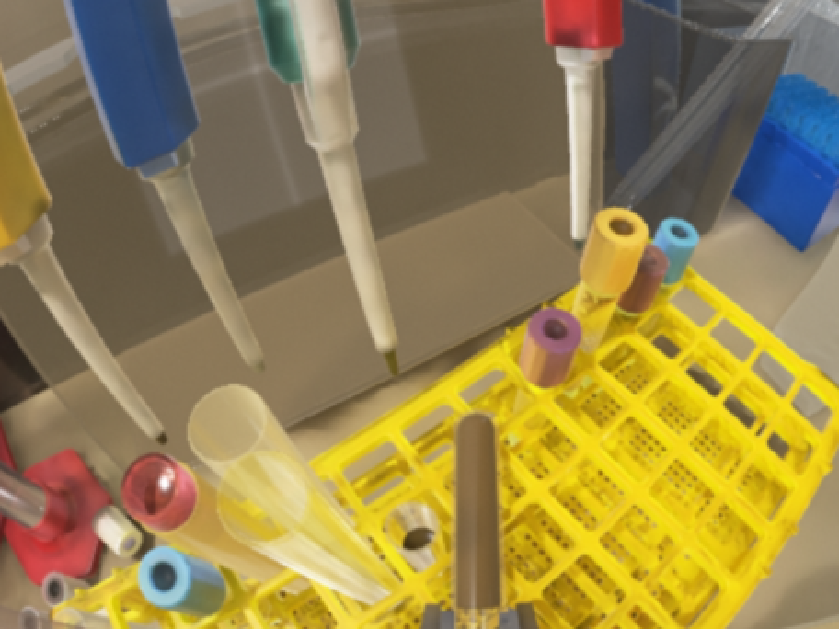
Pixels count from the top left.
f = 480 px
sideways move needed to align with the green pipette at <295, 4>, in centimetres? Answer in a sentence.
The side offset from the fingertips to the green pipette at <295, 4> works out to 4.1 centimetres to the left.
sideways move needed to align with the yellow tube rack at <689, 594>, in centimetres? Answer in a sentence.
The side offset from the fingertips to the yellow tube rack at <689, 594> works out to 6.9 centimetres to the right.
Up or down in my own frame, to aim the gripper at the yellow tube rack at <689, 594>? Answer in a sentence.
To aim directly at the yellow tube rack at <689, 594>, the end effector must shift, in its own frame, down.
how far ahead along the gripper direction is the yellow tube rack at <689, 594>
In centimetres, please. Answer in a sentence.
The fingertips would draw level with the yellow tube rack at <689, 594> after a forward move of 2.8 centimetres.
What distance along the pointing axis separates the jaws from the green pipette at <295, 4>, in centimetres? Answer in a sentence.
To be level with the green pipette at <295, 4>, the gripper must still advance 1.5 centimetres.
